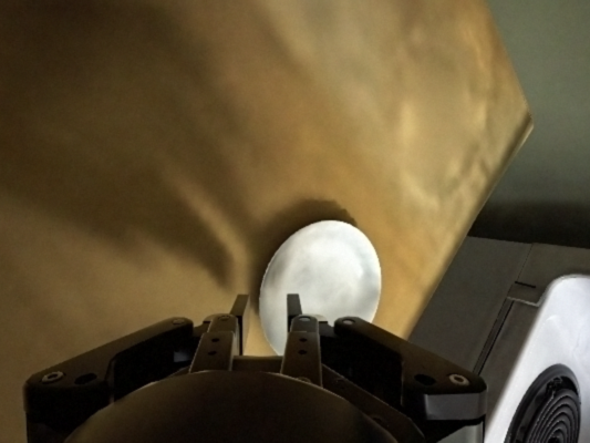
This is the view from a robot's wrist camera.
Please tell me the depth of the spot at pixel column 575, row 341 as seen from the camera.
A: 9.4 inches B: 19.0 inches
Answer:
B: 19.0 inches
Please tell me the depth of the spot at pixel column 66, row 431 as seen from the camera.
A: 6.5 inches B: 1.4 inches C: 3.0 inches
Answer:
C: 3.0 inches
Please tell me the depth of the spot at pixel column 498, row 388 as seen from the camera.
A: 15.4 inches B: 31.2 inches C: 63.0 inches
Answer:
A: 15.4 inches
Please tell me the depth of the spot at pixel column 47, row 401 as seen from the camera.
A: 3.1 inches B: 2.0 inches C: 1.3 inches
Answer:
A: 3.1 inches
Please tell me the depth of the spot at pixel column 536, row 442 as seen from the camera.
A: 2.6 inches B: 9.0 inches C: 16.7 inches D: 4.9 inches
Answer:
C: 16.7 inches
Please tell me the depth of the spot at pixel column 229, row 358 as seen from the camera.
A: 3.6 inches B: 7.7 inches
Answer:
A: 3.6 inches
